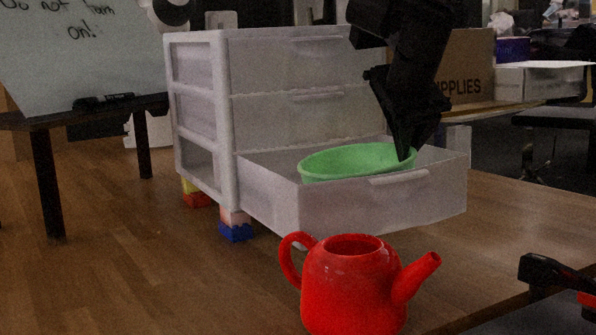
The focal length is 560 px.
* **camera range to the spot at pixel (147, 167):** 124.0 centimetres
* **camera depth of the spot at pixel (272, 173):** 67.4 centimetres
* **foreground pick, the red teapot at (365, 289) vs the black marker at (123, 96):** the red teapot
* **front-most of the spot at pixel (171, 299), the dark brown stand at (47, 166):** the spot at pixel (171, 299)
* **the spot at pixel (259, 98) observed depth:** 76.7 centimetres
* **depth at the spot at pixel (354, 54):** 82.0 centimetres
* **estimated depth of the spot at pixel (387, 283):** 53.1 centimetres
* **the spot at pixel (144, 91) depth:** 105.0 centimetres
